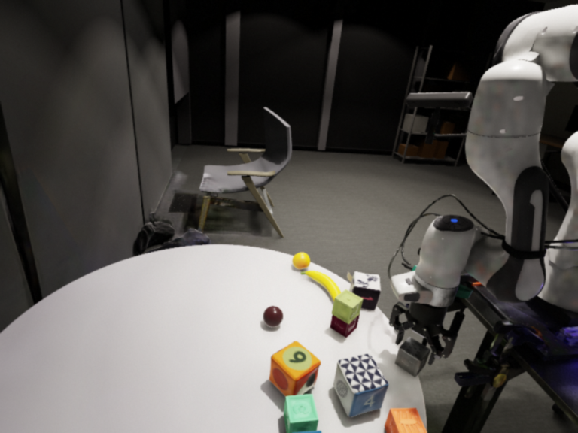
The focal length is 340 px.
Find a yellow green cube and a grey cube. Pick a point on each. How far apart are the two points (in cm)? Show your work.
Yellow green cube: at (345, 303), depth ≈ 85.1 cm
Grey cube: at (414, 362), depth ≈ 78.6 cm
Offset in the image plane ≈ 19.2 cm
Depth offset = 85.1 - 78.6 = 6.5 cm
Straight-line distance = √(offset in the image plane² + depth offset²) = √(19.2² + 6.5²) = 20.3 cm
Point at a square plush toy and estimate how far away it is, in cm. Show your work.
Pixel: (351, 373)
Edge pixels: (336, 391), (384, 376)
Size in the image = √((384 - 336)² + (391 - 376)²) = 50 px
Real size ≈ 10.9 cm
Depth = focal length × real size / size in the image = 340 × 10.9 / 50 = 74.1 cm
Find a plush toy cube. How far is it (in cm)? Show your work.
Pixel: (366, 290)
Edge pixels: (363, 273), (363, 308)
Size in the image = 308 - 273 = 35 px
Real size ≈ 10.3 cm
Depth = focal length × real size / size in the image = 340 × 10.3 / 35 = 100.1 cm
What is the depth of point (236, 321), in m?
0.906
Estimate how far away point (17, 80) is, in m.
1.000
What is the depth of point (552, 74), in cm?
53.4
